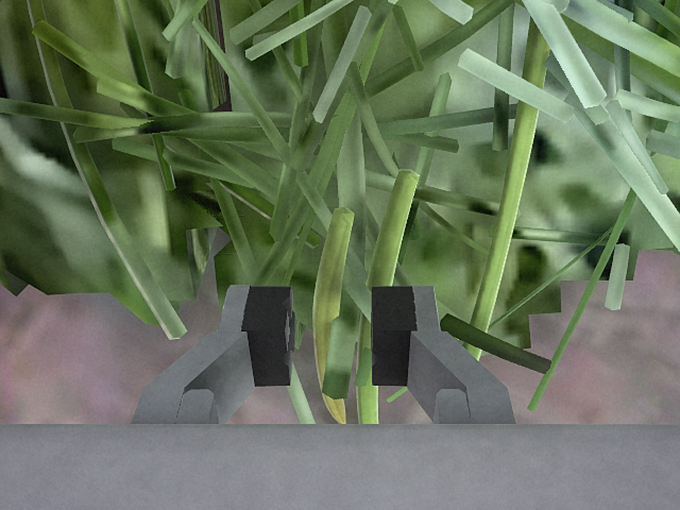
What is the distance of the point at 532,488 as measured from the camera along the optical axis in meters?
0.10

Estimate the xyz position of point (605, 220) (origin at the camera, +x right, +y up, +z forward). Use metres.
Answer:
(0.076, 0.010, 0.182)

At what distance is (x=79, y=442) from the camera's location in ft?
0.34

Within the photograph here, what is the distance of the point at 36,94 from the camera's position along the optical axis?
0.549 feet

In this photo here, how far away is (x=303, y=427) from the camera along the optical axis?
0.11 meters

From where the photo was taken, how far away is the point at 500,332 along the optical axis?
0.644 ft

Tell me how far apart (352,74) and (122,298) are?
0.10 metres

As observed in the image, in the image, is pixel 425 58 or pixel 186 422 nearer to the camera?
pixel 186 422

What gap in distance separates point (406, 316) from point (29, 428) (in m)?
0.07

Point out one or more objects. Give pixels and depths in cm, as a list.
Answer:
- loose green leaf (509, 215): 16.7 cm

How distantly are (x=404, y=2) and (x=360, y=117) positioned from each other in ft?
0.10

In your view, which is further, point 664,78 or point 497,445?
point 664,78

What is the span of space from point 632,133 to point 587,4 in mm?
30

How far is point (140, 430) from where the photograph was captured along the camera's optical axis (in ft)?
0.35

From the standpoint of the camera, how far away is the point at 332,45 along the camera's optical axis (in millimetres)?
152

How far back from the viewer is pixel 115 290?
19.4cm

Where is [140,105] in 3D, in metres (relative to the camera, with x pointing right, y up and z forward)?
(-0.049, 0.037, 0.161)

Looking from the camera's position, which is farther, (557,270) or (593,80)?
(557,270)
